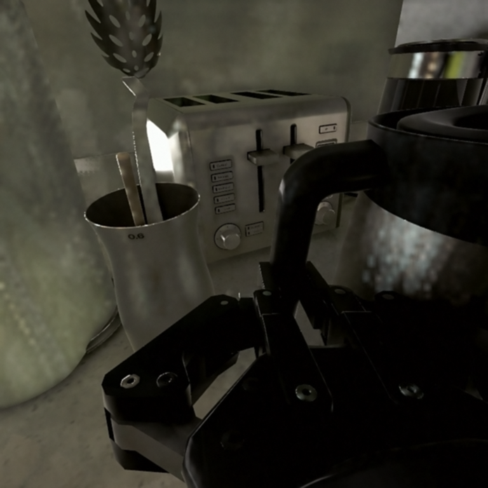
What is the lateral distance, with direction, from the gripper tips to the slotted serving spoon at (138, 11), in metres? Looks like 0.109 m left.
how far forward along the gripper's pointing direction is the slotted serving spoon relative to the finger tips
Answer in metres. 0.162 m along the approach axis.
To line the tool tip up with the slotted serving spoon, do you move up or down in the image? It has to go up to point at the slotted serving spoon.
